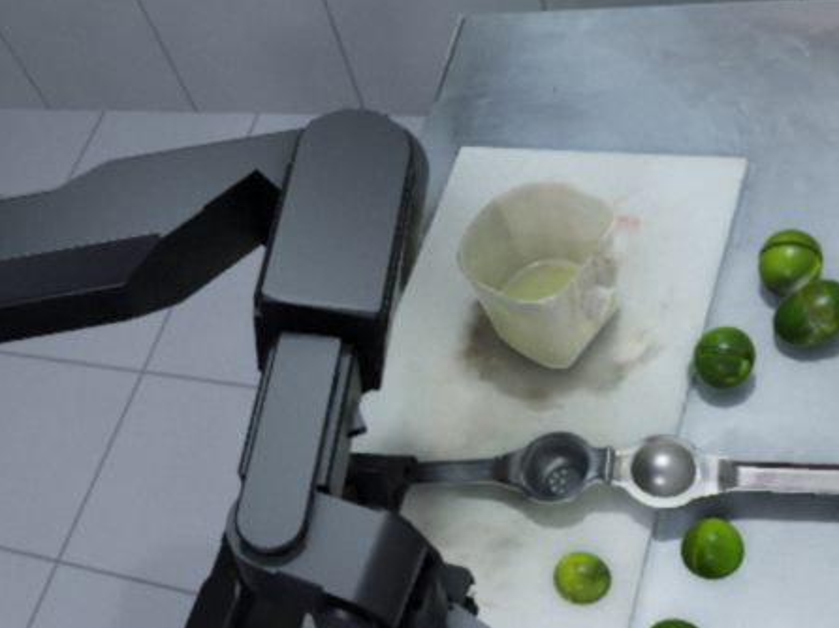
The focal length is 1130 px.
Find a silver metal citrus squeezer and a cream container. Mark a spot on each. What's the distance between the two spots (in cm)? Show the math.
Silver metal citrus squeezer: pixel (670, 474), depth ≈ 88.8 cm
Cream container: pixel (557, 307), depth ≈ 93.2 cm
Gap in the image plane ≈ 15.9 cm
Depth gap = 93.2 - 88.8 = 4.4 cm
Total distance = √(gap in the image plane² + depth gap²) = √(15.9² + 4.4²) = 16.5 cm
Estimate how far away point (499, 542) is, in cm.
95.4
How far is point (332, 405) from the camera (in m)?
0.689
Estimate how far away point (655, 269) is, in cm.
104.2
